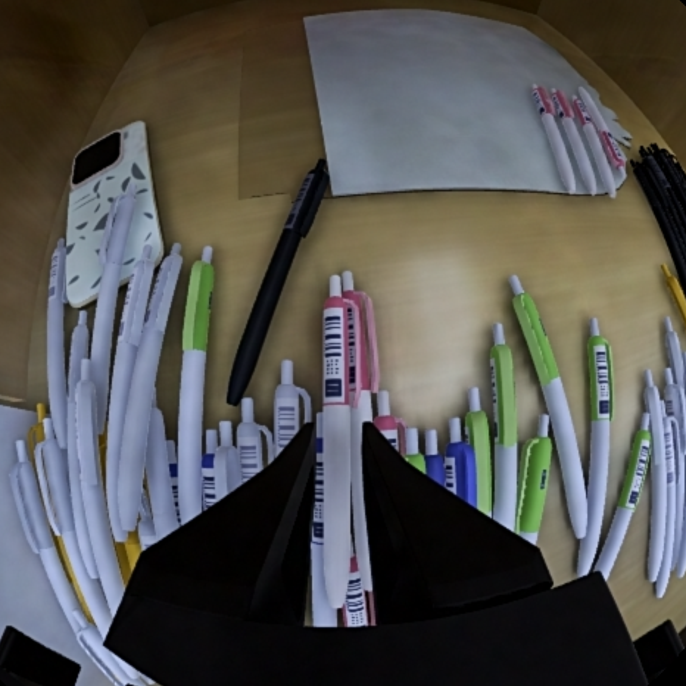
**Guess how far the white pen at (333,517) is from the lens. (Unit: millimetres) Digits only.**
115

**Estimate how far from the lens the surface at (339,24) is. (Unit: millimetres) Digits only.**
238

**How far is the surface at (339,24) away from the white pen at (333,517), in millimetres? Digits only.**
426

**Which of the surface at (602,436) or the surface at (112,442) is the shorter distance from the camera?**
surface at (112,442)

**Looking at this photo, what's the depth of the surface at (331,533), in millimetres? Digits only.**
114

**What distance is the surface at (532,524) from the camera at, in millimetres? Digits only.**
121

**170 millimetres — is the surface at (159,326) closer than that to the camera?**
yes

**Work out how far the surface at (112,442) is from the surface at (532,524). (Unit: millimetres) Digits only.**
187

